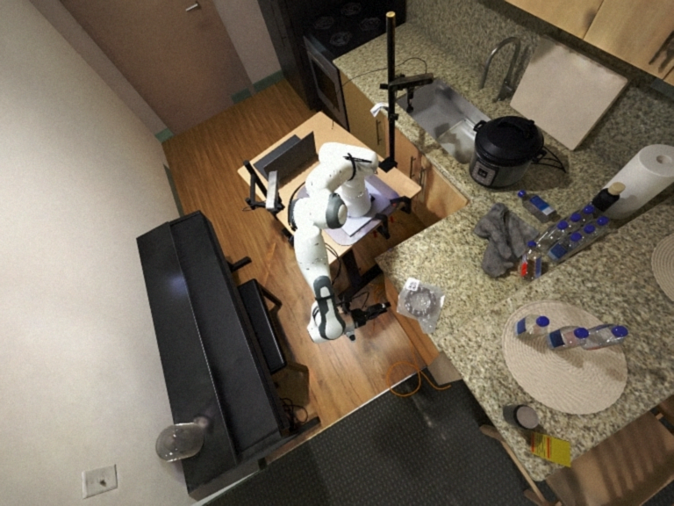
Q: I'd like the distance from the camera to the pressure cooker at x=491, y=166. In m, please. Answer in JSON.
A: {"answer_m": 1.32}
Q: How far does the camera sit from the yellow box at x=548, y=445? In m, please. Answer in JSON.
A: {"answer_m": 0.83}
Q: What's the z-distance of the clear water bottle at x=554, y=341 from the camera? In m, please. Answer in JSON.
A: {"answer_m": 0.97}
